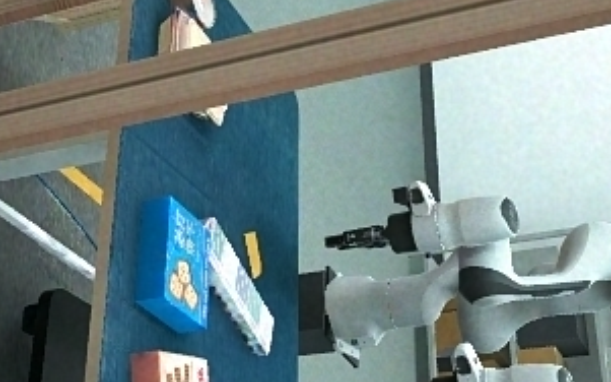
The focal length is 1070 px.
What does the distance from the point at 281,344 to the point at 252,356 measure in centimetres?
14.8

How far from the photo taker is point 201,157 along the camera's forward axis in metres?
1.912

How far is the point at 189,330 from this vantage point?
1704mm

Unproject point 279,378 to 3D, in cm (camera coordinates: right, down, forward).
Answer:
(-5.1, 36.3, 208.3)

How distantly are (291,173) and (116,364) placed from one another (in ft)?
2.915

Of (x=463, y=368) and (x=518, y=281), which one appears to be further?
(x=518, y=281)

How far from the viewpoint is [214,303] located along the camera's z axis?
73.33 inches

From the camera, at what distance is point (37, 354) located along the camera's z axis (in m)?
2.328

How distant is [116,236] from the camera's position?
1583mm

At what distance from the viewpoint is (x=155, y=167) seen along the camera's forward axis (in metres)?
1.736

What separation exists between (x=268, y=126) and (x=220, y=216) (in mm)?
363

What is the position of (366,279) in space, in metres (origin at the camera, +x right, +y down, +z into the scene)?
(0.136, 0.199, 2.437)

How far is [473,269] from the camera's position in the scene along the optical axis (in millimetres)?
1972

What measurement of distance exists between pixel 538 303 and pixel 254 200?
64.4cm

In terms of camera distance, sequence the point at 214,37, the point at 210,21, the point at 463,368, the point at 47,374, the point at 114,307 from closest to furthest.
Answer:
1. the point at 114,307
2. the point at 463,368
3. the point at 210,21
4. the point at 214,37
5. the point at 47,374

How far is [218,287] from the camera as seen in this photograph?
72.79 inches

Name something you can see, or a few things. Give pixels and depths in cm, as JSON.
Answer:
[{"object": "blue cracker box", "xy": [187, 281], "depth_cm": 166.4}, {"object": "long patterned package", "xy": [254, 317], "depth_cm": 193.4}]

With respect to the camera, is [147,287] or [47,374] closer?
[147,287]
